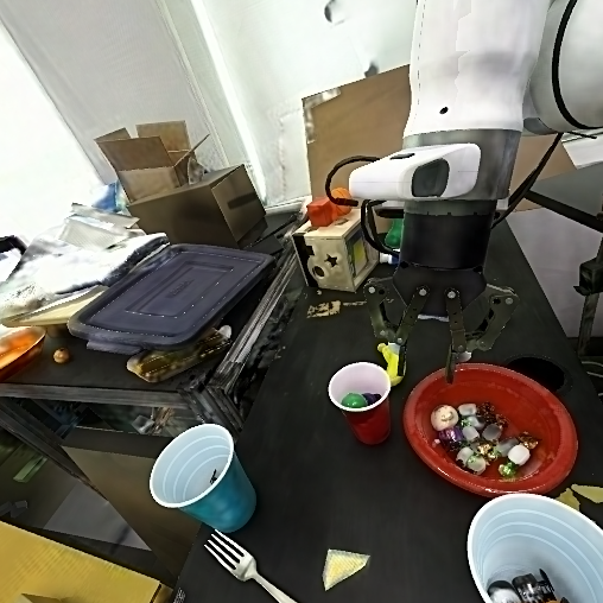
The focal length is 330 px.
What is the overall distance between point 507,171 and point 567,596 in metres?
0.350

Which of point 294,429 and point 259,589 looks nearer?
point 259,589

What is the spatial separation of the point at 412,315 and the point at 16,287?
2.689ft

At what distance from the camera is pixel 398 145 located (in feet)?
2.809

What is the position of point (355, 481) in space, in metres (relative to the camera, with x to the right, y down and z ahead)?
(0.070, 0.231, 0.392)

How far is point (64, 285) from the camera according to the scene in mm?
712

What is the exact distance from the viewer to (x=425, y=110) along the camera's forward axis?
0.247 meters

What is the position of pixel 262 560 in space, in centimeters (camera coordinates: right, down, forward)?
(-4.3, 29.9, 34.9)

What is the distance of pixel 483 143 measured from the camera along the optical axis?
23.1 cm

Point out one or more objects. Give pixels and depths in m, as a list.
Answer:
- blue cup [505, 553]: 0.268 m
- red bowl [535, 416]: 0.366 m
- storage lid [183, 279]: 0.724 m

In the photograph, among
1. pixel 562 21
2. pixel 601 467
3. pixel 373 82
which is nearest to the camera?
pixel 562 21

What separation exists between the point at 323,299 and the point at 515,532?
56.1 cm

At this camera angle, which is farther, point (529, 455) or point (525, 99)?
point (529, 455)

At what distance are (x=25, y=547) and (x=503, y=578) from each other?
1.917ft

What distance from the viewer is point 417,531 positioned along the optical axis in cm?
32.7

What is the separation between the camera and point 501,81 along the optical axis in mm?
223

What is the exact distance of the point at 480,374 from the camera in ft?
1.366

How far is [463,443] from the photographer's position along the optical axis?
376 millimetres
